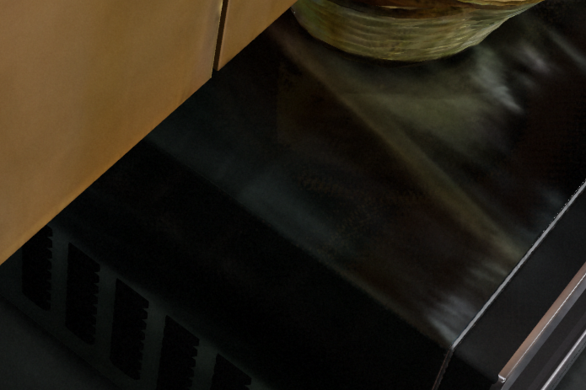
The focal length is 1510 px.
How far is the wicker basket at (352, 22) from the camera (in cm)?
91.6
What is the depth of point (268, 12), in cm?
64.7
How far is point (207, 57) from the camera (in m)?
0.62
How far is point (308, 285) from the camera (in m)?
0.83
